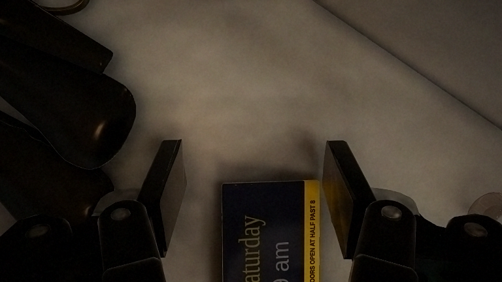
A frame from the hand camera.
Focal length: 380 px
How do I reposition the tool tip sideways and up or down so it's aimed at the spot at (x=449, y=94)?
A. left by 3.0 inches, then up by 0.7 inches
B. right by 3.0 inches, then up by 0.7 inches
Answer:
B.
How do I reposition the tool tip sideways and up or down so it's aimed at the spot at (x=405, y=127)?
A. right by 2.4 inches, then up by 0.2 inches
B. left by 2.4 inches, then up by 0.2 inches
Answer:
A.
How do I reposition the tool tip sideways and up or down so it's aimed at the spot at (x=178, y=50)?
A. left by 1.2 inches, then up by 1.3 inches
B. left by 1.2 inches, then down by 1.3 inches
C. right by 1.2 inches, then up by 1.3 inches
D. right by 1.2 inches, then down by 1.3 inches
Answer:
A.
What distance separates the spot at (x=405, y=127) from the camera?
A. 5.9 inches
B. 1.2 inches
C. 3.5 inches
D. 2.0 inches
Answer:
A.
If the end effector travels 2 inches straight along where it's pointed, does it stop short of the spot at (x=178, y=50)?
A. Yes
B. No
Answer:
B.
